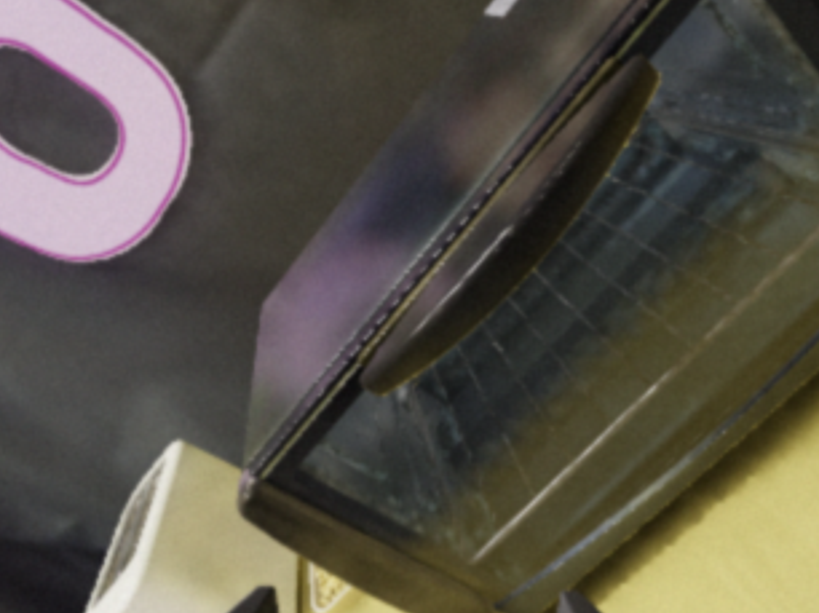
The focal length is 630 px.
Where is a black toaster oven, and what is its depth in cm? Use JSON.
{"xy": [649, 309], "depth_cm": 26.8}
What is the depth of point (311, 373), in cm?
28.9
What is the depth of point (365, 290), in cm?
29.1
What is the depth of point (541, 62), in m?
0.265
